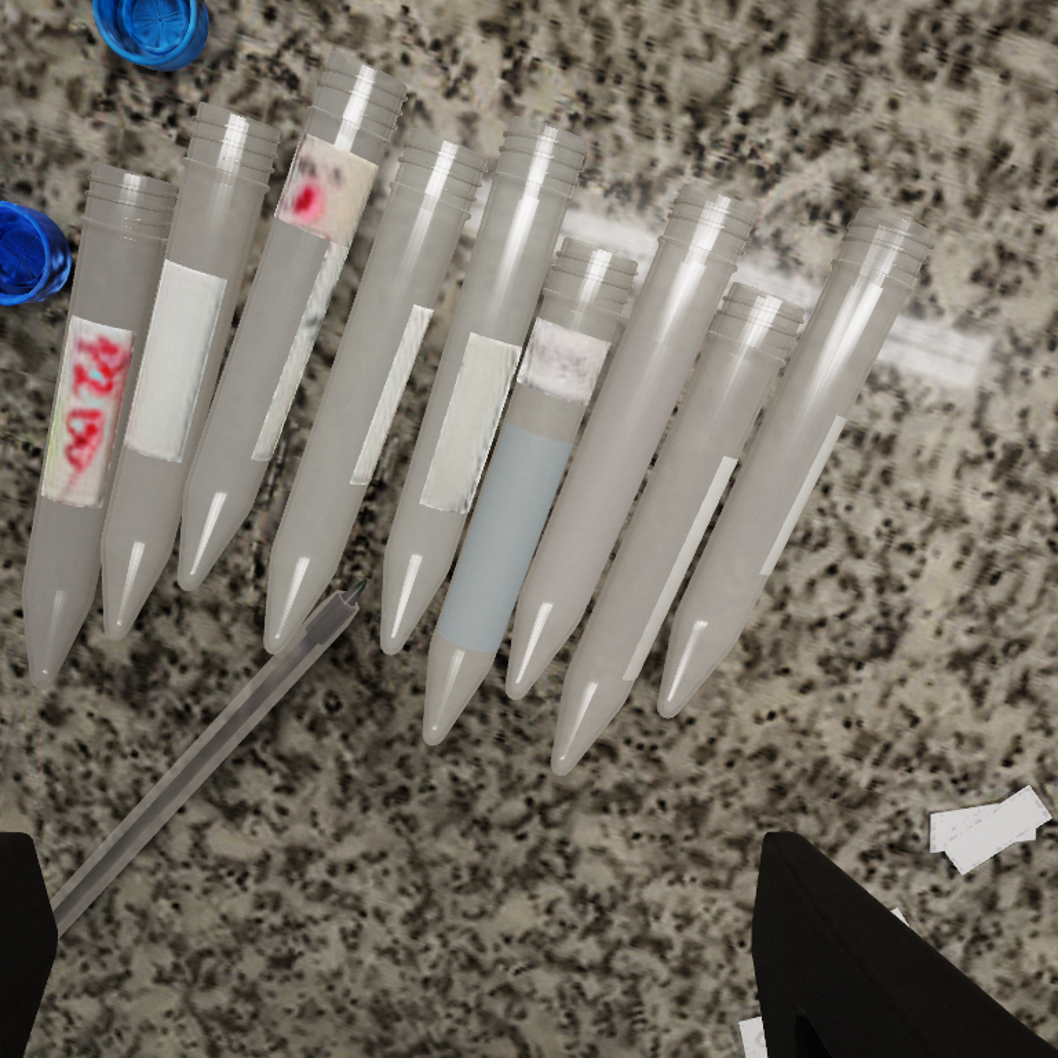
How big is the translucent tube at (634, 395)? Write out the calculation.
Real size: about 11.7 cm
Edges: (506, 692), (723, 193)
Size in the image = sqrt((723 - 506)^2 + (692 - 193)^2) = 544 px
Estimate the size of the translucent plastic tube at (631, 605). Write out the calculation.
Real size: about 11.8 cm
Edges: (556, 775), (770, 293)
Size in the image = sqrt((770 - 556)^2 + (775 - 293)^2) = 527 px
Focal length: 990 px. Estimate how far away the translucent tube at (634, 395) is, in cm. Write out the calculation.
Distance = focal length * real size / size in the image = 990 * 11.7 / 544 = 21.3 cm
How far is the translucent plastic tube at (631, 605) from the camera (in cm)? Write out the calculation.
Distance = focal length * real size / size in the image = 990 * 11.8 / 527 = 22.2 cm
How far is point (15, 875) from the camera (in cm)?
8.6
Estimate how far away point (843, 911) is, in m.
0.072
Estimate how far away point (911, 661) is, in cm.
23.6
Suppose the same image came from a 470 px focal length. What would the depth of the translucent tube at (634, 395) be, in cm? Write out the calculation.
Distance = focal length * real size / size in the image = 470 * 11.7 / 544 = 10.1 cm
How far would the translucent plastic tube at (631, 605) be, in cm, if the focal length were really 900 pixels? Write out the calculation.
Distance = focal length * real size / size in the image = 900 * 11.8 / 527 = 20.2 cm
